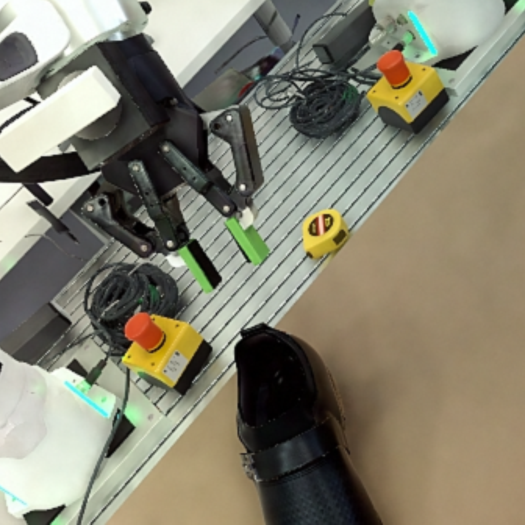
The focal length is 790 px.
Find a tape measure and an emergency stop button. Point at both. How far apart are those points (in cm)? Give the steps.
Tape measure: pixel (319, 232), depth ≈ 103.0 cm
Emergency stop button: pixel (149, 357), depth ≈ 98.7 cm
Offset in the image plane ≈ 26.4 cm
Depth offset = 103.0 - 98.7 = 4.3 cm
Distance = √(offset in the image plane² + depth offset²) = √(26.4² + 4.3²) = 26.7 cm
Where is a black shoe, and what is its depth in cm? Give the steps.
Position in the image: (271, 402)
Edge pixels: (245, 448), (345, 415)
Size in the image = √((345 - 245)² + (448 - 415)²) = 105 px
Real size ≈ 8.5 cm
Depth = focal length × real size / size in the image = 790 × 8.5 / 105 = 64.0 cm
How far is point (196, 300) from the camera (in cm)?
111.1
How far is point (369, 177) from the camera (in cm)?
109.2
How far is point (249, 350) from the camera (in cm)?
67.7
